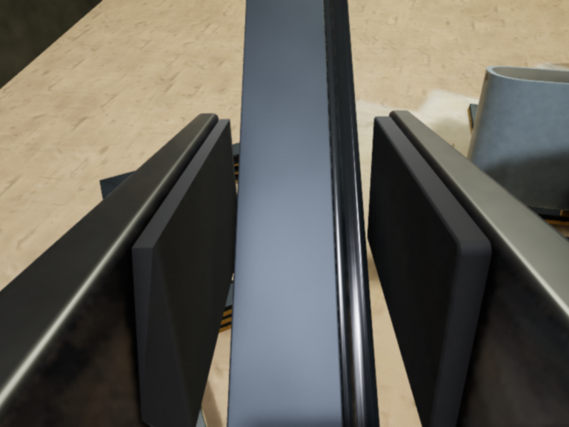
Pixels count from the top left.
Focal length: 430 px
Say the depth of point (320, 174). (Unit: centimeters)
Its depth is about 9.3 cm.
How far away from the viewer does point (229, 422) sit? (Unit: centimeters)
Somewhere near 7.5 cm.
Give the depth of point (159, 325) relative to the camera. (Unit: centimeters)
It's roughly 4.4 cm from the lens.
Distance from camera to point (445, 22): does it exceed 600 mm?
Yes.
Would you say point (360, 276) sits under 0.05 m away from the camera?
No.
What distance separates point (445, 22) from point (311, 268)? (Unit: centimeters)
Estimated: 87.2 cm.
